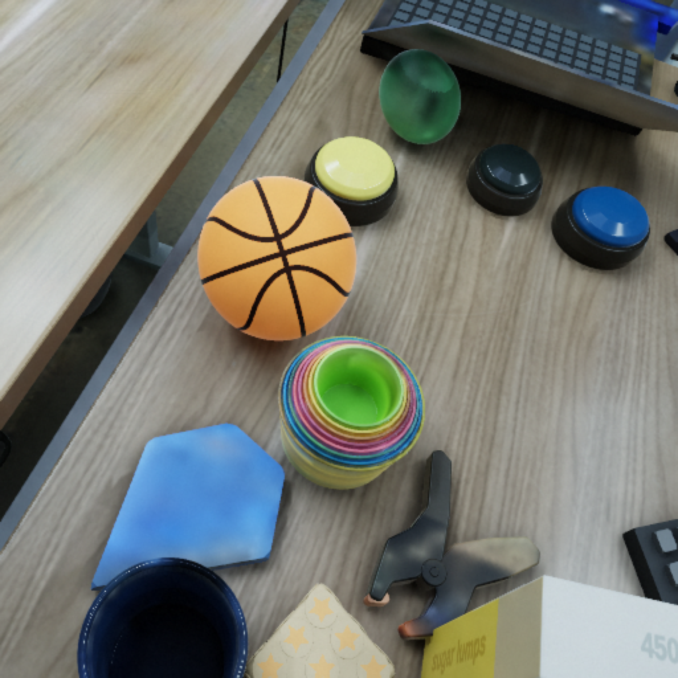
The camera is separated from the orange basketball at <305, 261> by 420 mm.
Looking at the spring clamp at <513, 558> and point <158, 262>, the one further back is point <158, 262>.
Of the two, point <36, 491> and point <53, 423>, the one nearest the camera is point <36, 491>.
